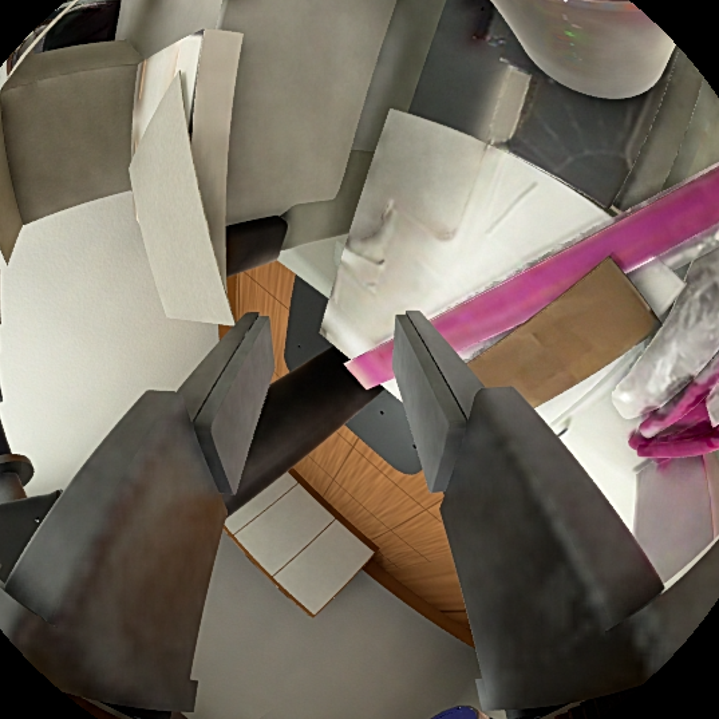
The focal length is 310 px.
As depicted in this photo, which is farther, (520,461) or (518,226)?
(518,226)

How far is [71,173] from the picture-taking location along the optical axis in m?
0.117

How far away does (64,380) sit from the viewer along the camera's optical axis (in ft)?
3.737

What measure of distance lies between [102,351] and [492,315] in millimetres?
1864

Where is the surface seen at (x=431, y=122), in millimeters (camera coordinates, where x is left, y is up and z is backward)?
(-45, 140, -142)

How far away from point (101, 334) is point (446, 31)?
1.811 metres

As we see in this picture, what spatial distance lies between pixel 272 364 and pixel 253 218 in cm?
11.9

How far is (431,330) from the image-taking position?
74 mm

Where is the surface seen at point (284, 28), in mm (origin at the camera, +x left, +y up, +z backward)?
(32, 148, -77)

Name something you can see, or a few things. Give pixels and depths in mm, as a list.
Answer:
- long pink strip (667, 236): 86 mm
- off-white cardboard sheet (178, 217): 98 mm
- flat brown rectangle (597, 327): 130 mm
- open cardboard box (71, 155): 106 mm

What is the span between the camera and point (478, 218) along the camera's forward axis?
0.157m

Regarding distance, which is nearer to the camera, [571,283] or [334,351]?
[571,283]

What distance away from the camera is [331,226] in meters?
0.218

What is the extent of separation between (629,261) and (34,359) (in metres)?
1.920

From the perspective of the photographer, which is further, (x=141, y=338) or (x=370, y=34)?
(x=141, y=338)

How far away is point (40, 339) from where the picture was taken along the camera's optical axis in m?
0.907

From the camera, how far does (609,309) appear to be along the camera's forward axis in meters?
0.122

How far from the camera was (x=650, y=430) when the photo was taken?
0.504 ft
